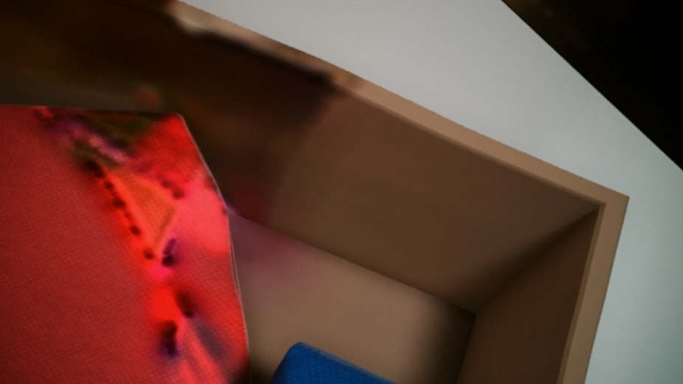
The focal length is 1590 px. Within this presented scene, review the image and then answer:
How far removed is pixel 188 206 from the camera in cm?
32.2

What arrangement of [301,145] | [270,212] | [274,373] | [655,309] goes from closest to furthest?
[274,373] → [301,145] → [270,212] → [655,309]

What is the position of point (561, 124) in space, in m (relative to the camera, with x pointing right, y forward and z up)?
(0.055, 0.396, 0.017)

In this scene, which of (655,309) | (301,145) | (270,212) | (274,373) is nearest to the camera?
(274,373)

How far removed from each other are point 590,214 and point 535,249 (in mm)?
19

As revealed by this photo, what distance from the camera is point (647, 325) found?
38.2 centimetres

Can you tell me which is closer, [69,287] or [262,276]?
[69,287]

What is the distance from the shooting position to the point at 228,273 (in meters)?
0.324

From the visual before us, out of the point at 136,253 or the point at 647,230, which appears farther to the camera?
the point at 647,230

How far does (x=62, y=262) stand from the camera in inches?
12.11

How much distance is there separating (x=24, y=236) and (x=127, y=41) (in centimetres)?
4.3

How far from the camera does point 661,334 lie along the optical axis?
15.03 inches

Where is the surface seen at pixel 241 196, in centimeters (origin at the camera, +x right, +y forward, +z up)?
(-2.2, 34.9, -0.1)

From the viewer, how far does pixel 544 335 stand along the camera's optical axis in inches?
12.43

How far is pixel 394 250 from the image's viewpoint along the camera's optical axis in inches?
13.79

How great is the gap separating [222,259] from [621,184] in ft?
0.389

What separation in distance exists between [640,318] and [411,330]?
2.41 inches

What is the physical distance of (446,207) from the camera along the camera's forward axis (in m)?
0.331

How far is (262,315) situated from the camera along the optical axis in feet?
1.143

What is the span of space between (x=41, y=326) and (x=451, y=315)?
0.327 feet

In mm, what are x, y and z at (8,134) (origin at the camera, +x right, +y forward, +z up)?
(-66, 315, 11)
